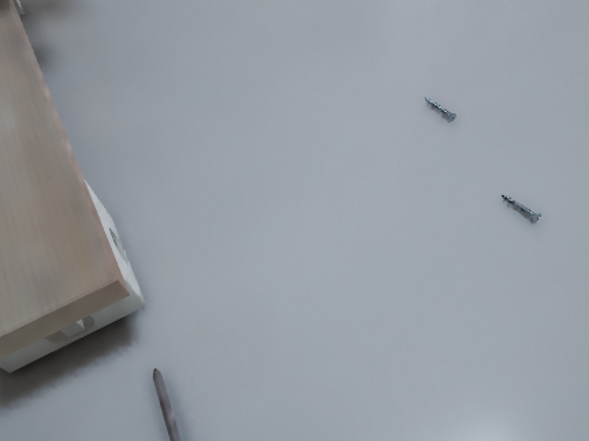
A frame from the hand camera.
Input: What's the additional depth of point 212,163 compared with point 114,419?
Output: 0.118 m
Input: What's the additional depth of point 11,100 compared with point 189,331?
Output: 0.058 m
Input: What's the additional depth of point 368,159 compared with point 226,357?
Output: 0.086 m
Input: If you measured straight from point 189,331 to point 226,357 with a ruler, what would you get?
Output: 0.029 m
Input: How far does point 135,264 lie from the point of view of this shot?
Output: 0.315 m
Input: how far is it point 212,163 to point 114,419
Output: 0.192 m
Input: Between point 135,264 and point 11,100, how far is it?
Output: 0.138 m
